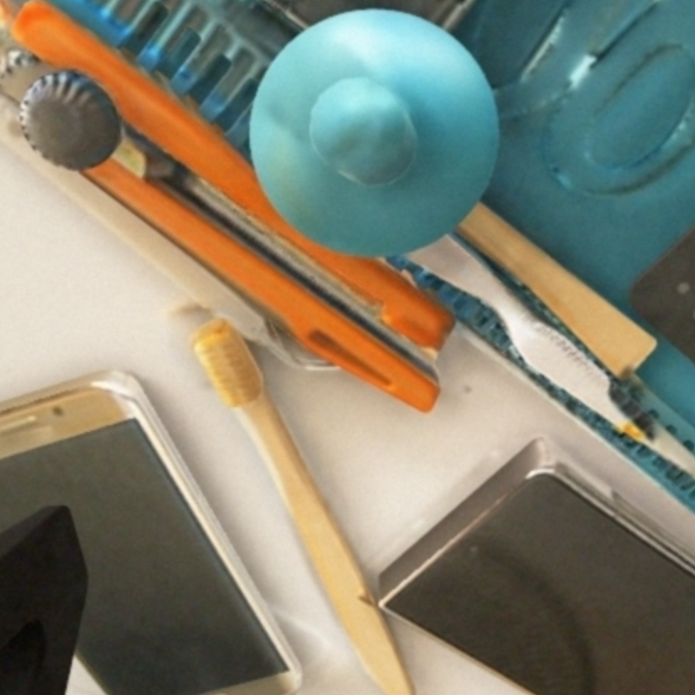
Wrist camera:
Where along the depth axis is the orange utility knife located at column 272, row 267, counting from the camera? 22.3 cm.
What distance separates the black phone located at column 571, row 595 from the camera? 27.0 cm.
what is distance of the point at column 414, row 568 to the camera 26.8 cm.
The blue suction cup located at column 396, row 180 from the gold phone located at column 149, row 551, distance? 15.1 cm.
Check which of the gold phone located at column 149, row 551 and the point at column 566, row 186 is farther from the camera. The gold phone located at column 149, row 551.
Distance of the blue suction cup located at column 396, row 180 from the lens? 18.7 cm.
